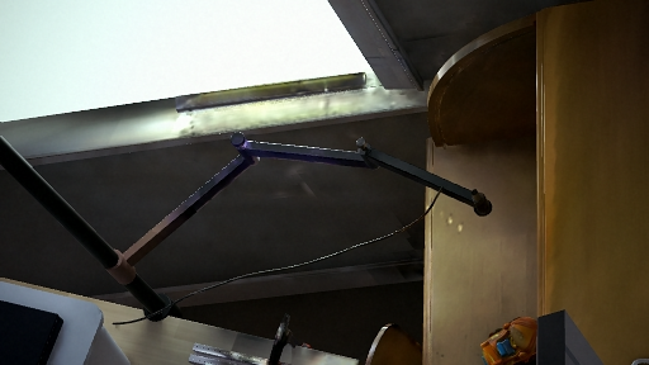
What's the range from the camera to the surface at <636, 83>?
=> 3.54 metres.
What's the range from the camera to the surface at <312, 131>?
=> 4.31 metres.
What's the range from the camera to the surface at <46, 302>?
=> 3.99 metres.
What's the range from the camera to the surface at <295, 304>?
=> 4.98 metres.
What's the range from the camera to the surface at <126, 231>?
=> 4.76 metres.
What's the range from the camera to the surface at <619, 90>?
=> 3.55 metres.
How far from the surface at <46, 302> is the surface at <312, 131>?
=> 0.67 metres.
